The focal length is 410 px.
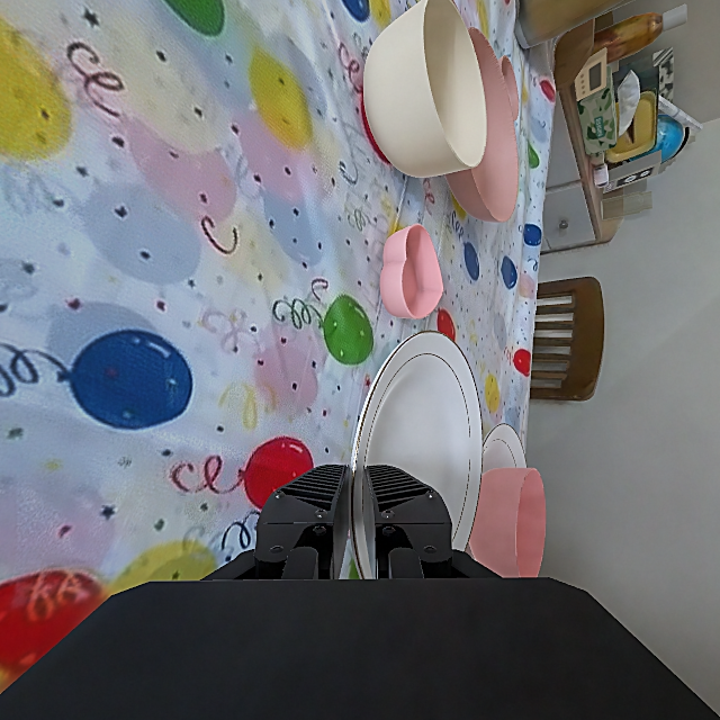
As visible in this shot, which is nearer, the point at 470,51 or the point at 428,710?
the point at 428,710

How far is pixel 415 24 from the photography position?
9.44 inches

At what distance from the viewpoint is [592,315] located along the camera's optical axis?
3.776 feet

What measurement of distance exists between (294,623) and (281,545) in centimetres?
4.9

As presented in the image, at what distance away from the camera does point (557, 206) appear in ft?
3.674

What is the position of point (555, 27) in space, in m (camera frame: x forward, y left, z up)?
(0.587, -0.282, 0.480)

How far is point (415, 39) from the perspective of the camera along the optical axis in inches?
9.39

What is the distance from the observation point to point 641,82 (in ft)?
3.165

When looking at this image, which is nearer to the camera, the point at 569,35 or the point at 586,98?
the point at 569,35

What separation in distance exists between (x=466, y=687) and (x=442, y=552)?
5.6 centimetres

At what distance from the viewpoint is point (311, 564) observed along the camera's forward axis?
0.094m

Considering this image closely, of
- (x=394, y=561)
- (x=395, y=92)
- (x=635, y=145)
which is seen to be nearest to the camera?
(x=394, y=561)

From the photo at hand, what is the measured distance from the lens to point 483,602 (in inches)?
2.39

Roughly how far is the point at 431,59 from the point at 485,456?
0.363 metres

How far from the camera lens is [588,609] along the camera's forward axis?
0.059 m

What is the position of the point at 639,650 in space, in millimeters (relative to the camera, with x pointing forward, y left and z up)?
(51, -35, -36)

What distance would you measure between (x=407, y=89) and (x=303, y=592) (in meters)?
0.276
